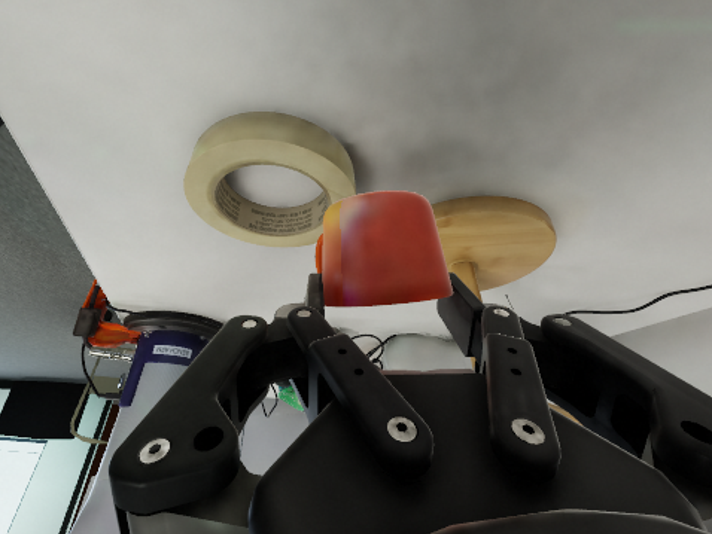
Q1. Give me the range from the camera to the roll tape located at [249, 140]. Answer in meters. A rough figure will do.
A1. The roll tape located at [249, 140] sits about 0.17 meters away.

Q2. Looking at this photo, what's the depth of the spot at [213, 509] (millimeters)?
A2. The spot at [213, 509] sits about 70 millimeters away.

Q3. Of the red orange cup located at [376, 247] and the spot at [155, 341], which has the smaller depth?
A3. The red orange cup located at [376, 247], I think.

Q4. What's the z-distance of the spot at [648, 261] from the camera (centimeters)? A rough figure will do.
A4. The depth is 37 centimeters.

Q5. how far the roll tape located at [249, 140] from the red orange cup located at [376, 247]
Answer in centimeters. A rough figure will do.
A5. Straight line: 10 centimeters.

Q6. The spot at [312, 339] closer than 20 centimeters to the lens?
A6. yes

